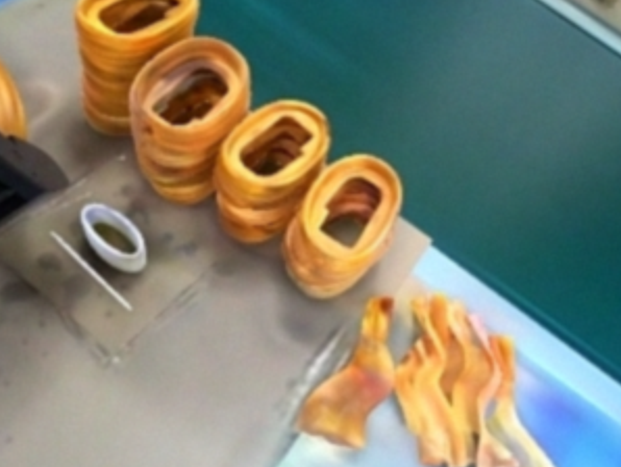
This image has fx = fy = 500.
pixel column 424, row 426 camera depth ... 344 millimeters.
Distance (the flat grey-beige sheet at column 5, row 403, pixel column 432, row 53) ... 504 millimeters.
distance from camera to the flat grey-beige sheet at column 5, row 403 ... 297 millimeters.
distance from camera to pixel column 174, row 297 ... 352 millimeters.
